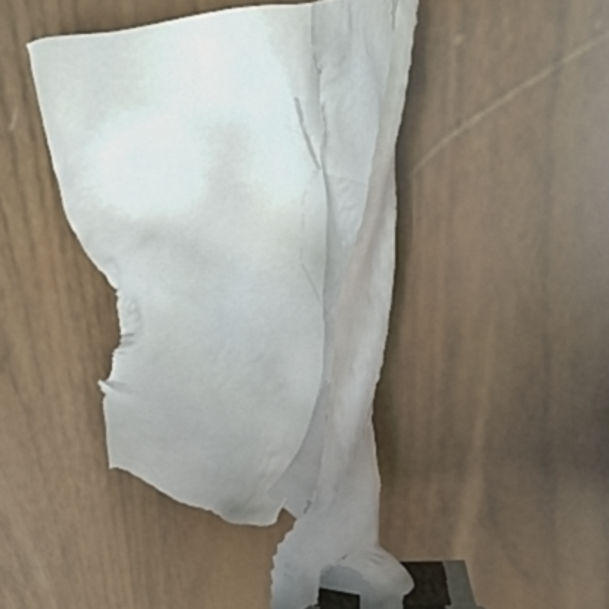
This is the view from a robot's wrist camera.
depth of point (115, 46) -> approximately 18.5 cm
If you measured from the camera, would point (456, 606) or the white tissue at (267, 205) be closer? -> point (456, 606)
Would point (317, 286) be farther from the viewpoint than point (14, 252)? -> no
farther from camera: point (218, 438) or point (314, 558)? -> point (218, 438)
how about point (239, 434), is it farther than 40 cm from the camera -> no
